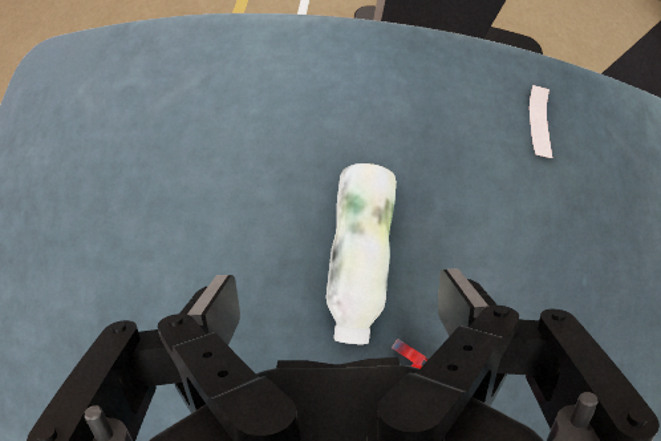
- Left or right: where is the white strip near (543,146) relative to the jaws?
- Right.
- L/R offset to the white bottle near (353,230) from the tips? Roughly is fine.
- 1 cm to the right.
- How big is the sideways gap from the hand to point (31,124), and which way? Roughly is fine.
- 32 cm to the left.
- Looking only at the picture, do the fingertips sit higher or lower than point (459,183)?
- Lower.
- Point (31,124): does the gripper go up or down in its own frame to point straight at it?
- Up.
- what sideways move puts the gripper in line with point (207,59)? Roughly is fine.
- 11 cm to the left.
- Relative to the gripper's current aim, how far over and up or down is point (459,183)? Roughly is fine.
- 9 cm to the right, 3 cm up.
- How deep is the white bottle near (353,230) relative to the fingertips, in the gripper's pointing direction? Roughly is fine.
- About 7 cm.
